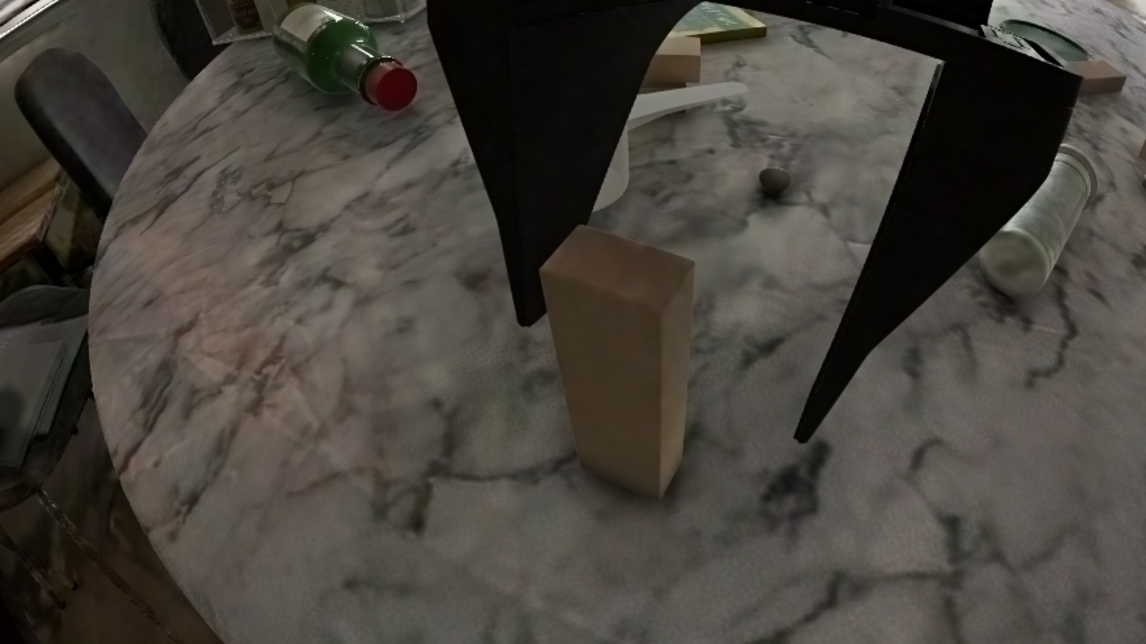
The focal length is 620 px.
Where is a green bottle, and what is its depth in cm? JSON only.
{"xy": [328, 41], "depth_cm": 28.9}
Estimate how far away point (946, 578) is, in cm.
14.4
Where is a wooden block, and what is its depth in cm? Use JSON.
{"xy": [614, 278], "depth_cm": 10.8}
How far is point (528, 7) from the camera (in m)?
0.104
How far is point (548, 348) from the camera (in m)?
0.197
